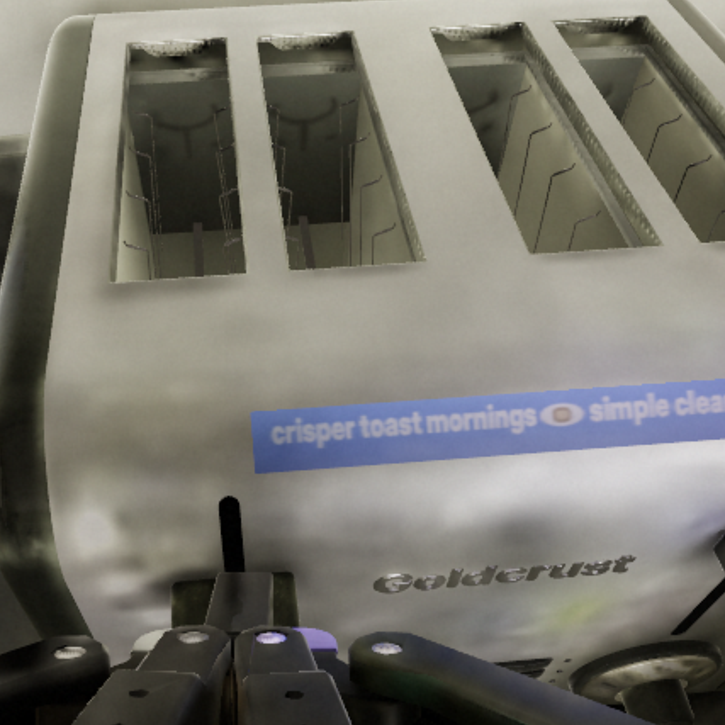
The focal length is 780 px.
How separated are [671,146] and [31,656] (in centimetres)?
28.5

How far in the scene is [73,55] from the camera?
0.902ft

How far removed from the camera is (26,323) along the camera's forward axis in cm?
18.8

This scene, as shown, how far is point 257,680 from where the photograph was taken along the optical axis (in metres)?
0.099

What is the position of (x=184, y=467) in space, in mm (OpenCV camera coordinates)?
(-41, 24, 176)

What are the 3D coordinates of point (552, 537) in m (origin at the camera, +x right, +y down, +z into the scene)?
(0.046, 0.043, 0.198)

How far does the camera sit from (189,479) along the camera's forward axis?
6.93 inches

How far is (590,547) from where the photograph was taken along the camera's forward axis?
0.205 meters

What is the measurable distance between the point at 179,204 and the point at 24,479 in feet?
0.625

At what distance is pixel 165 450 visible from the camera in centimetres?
17.5

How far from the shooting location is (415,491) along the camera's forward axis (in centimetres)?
18.5

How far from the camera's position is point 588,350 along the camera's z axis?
19.5cm

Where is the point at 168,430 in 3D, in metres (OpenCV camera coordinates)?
(-0.045, 0.016, 0.176)

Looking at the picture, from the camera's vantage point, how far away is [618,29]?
0.314 metres

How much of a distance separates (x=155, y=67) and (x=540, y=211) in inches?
6.22
